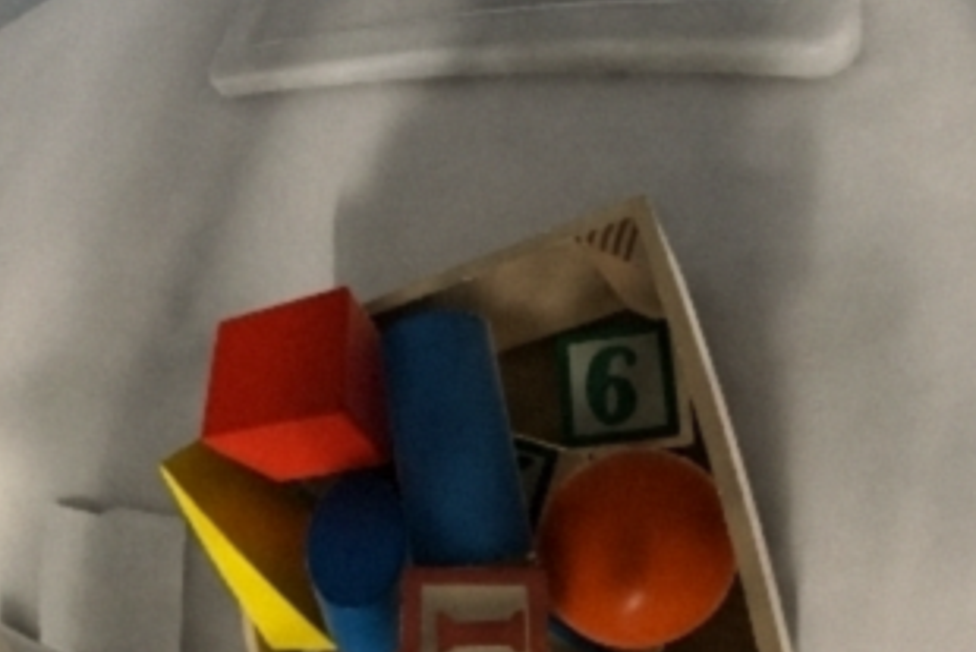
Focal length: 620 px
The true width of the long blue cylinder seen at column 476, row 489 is 0.03 m.
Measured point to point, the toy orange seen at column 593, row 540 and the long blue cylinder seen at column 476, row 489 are 0.03 m apart.
